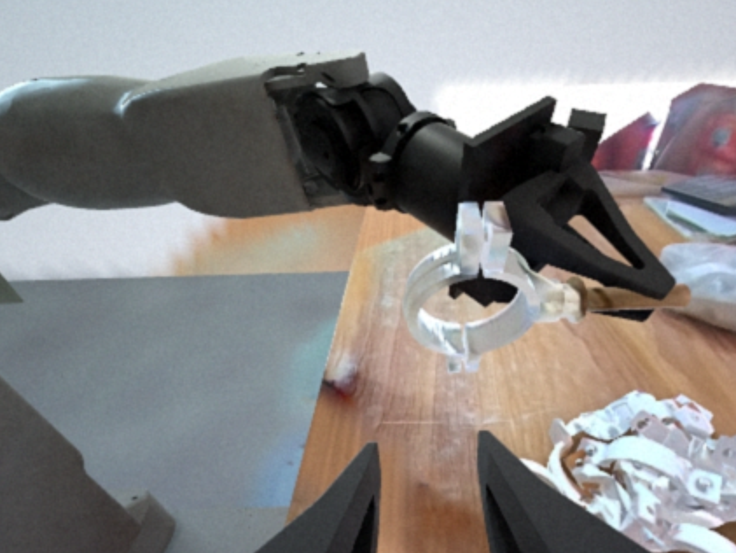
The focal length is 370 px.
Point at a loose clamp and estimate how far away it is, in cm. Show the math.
Position in the image: (645, 510)
Endpoints: (611, 471), (662, 526)
Size in the image = √((662 - 611)² + (526 - 471)²) = 75 px
Physical size ≈ 4.8 cm
Depth = focal length · physical size / size in the image = 370 · 4.8 / 75 = 23.7 cm
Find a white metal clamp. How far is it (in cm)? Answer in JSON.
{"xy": [539, 298], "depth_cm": 16.5}
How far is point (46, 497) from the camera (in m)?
0.319
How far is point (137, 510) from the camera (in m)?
0.639
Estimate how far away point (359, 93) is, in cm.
23.6
